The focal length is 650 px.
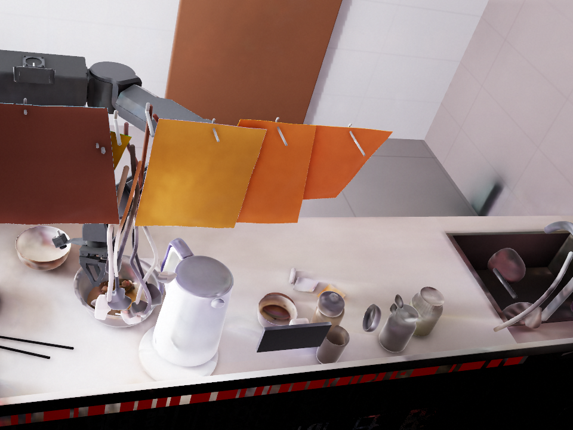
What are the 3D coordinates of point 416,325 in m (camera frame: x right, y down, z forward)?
(0.363, 0.308, 1.805)

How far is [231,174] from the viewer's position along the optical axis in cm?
114.0

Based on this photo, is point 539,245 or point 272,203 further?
point 539,245

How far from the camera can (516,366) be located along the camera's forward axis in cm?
215.3

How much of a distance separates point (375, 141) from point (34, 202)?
24.13 inches

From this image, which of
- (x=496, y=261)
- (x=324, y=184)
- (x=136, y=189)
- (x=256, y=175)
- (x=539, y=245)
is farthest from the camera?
(x=539, y=245)

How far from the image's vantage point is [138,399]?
4.817ft

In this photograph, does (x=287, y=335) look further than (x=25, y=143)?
Yes

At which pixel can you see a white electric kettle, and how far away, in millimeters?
(197, 335), 1479 millimeters

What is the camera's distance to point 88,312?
62.58 inches

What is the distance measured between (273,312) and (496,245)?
3.308 feet

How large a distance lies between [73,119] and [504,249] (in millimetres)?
1733

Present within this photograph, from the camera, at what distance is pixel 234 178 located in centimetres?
115.1

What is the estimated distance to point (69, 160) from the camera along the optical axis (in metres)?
0.994

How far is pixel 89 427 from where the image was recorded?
63.99 inches

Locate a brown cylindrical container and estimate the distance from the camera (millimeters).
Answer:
(330, 310), 1621 millimeters

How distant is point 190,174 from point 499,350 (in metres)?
1.134

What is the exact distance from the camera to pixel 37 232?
67.75 inches

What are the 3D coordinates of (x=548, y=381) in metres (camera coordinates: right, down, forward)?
(0.866, 0.551, 2.136)
